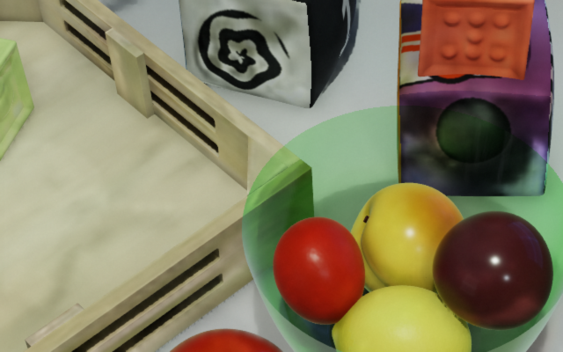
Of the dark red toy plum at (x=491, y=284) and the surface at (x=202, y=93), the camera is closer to the dark red toy plum at (x=491, y=284).
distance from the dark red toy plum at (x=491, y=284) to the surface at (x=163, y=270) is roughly 15.5 cm
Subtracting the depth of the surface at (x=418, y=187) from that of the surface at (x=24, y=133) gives 12.1 cm.
